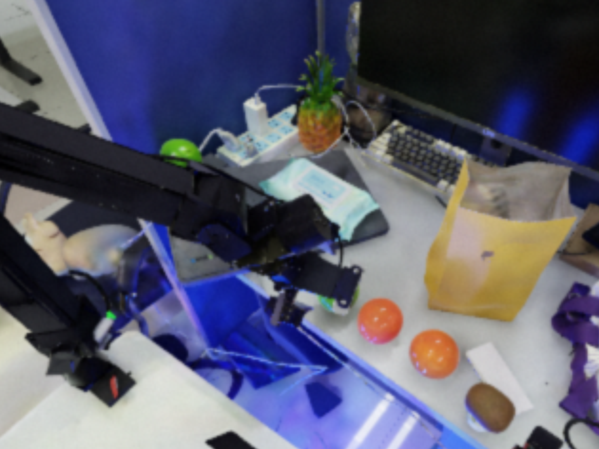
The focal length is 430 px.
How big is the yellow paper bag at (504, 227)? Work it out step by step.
Actual size ≈ 27.2 cm
Edge pixels: (471, 315), (530, 161)
Apparent size = sqrt((530 - 471)^2 + (315 - 161)^2) = 165 px
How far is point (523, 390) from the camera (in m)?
0.683
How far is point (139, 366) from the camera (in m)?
0.669
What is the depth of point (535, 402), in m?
0.673
